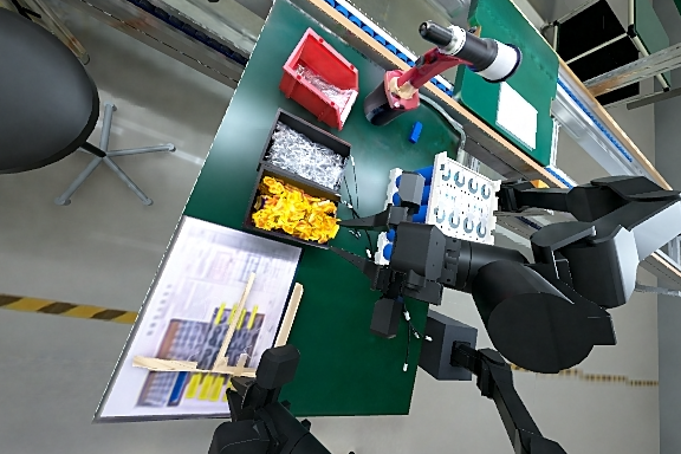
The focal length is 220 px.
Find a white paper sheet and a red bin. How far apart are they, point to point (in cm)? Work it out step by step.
White paper sheet: pixel (514, 112), depth ≈ 74.0 cm
Red bin: pixel (322, 57), depth ≈ 45.4 cm
Offset in the image plane ≈ 62.0 cm
Depth offset = 74.0 - 45.4 = 28.6 cm
Straight-line distance = √(offset in the image plane² + depth offset²) = √(62.0² + 28.6²) = 68.3 cm
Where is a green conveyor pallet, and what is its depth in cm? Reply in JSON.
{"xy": [500, 23], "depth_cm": 74.6}
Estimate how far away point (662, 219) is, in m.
0.24
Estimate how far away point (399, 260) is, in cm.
19.9
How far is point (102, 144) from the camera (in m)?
0.87
